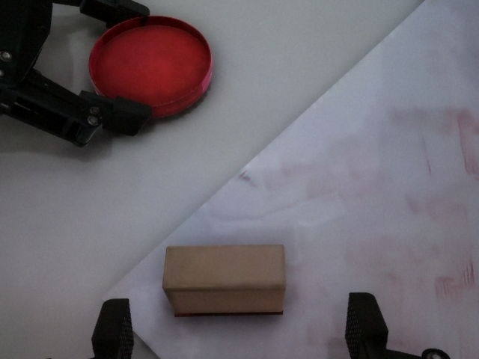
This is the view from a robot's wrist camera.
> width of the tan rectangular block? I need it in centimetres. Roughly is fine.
About 5 centimeters.
